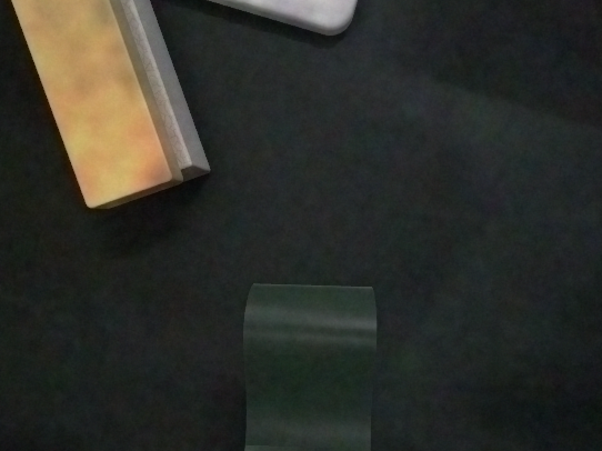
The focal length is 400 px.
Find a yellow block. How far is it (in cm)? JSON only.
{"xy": [124, 113], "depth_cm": 11.4}
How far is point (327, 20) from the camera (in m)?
0.14
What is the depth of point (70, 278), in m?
0.15
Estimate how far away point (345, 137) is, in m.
0.15
